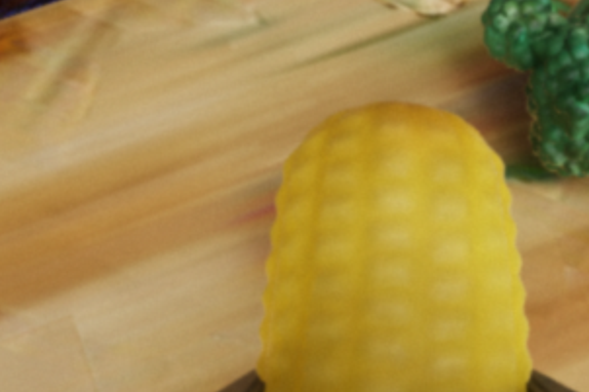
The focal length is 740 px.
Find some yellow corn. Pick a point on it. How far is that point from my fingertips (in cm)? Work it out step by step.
Where the fingertips would meet: at (388, 388), depth ≈ 10.6 cm
Yellow corn: at (379, 287), depth ≈ 8.5 cm
Forward = object depth - fingertip depth = 8.5 - 10.6 = -2.1 cm
Right of the fingertips ≈ -0.1 cm
Down from the fingertips ≈ -1.5 cm
Total distance = sqrt(forward^2 + right^2 + down^2) = sqrt((-2.1)^2 + (-0.1)^2 + (-1.5)^2) = 2.6 cm
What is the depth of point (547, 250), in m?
0.189
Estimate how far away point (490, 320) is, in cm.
8.7
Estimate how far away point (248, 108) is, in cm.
19.0
